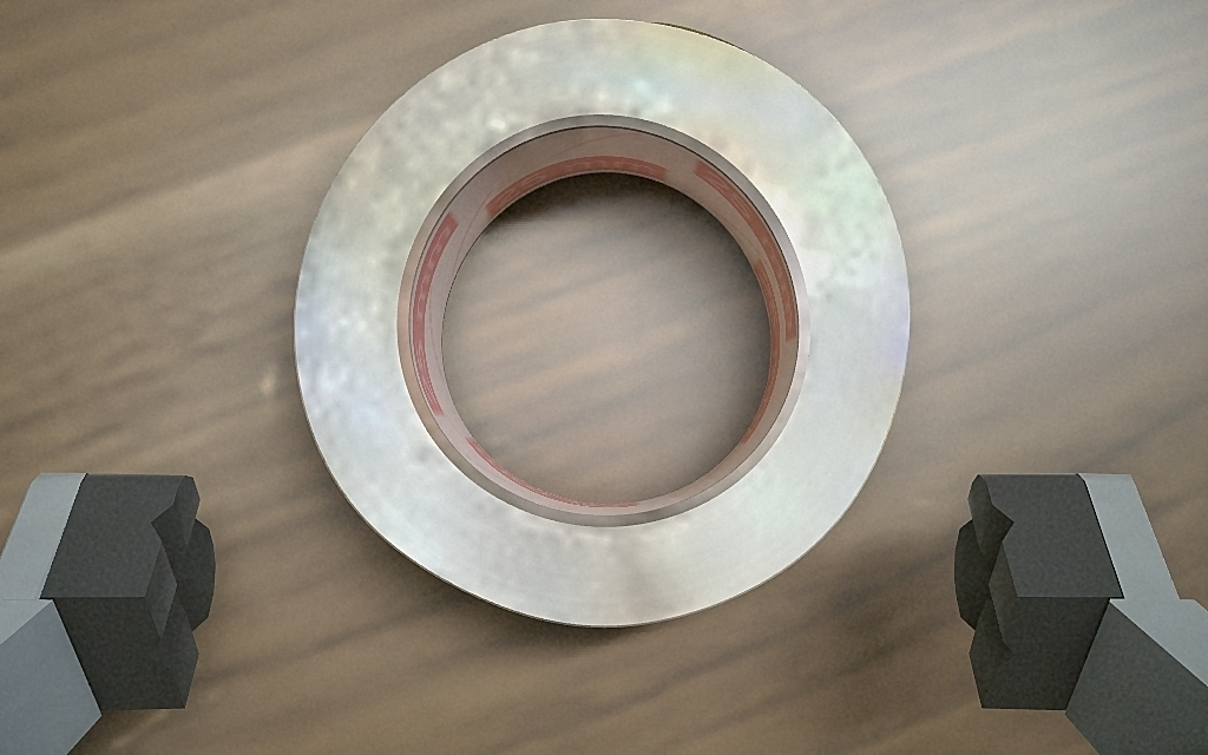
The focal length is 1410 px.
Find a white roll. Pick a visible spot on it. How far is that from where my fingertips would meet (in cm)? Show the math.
Where the fingertips would meet: at (584, 504), depth ≈ 14.6 cm
White roll: at (539, 85), depth ≈ 15.3 cm
Forward = object depth - fingertip depth = 15.3 - 14.6 = 0.7 cm
Right of the fingertips ≈ -0.5 cm
Down from the fingertips ≈ -4.5 cm
Distance = sqrt(forward^2 + right^2 + down^2) = sqrt(0.7^2 + (-0.5)^2 + (-4.5)^2) = 4.6 cm
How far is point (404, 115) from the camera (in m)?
0.15
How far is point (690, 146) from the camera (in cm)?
15.3
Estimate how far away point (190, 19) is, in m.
0.18
